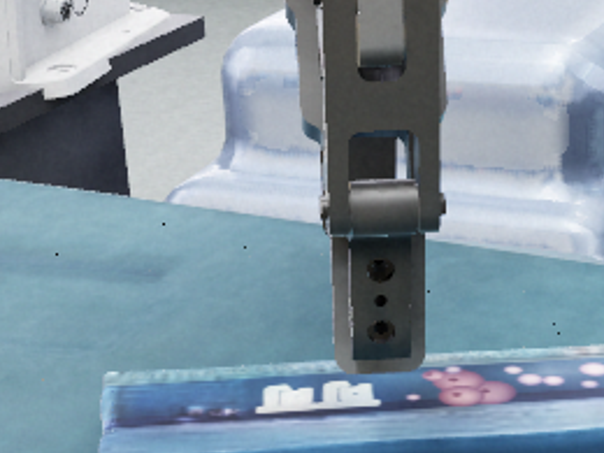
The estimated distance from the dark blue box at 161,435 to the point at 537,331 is 0.153 m.
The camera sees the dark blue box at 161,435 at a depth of 0.393 m.
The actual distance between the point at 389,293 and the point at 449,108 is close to 0.399 m.
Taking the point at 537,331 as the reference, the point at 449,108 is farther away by 0.239 m.
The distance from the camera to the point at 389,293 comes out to 0.340 m.
